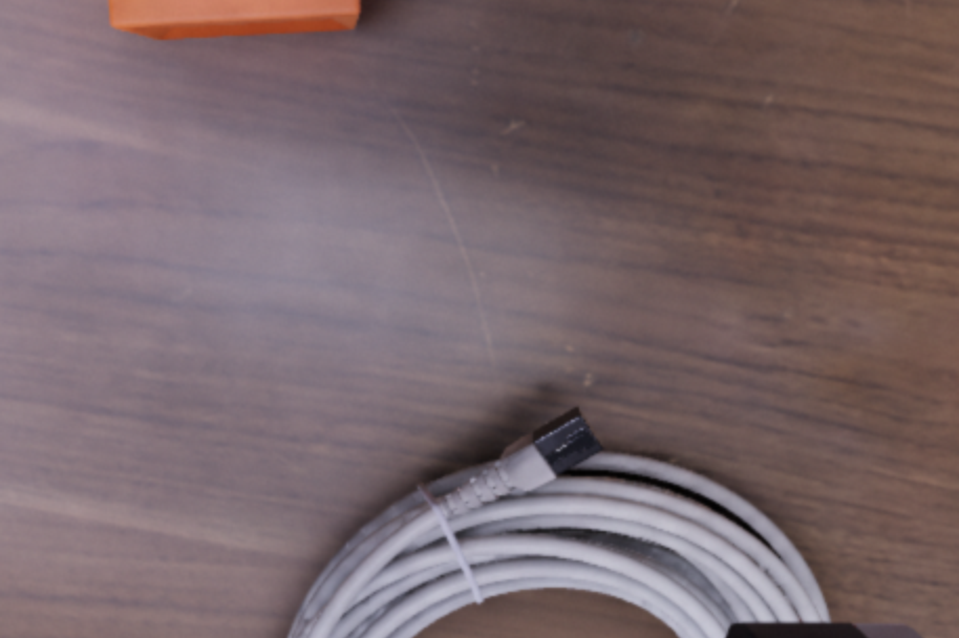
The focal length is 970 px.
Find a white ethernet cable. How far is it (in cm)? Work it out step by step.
Pixel: (401, 586)
Opposite edges: (332, 557), (801, 557)
Span in pixels = 801 - 332 = 469 px
Real span ≈ 13.1 cm
Depth = focal length · real span / span in pixels = 970 · 13.1 / 469 = 27.1 cm
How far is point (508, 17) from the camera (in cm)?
25.7
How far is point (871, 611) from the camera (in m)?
0.28
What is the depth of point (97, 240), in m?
0.26
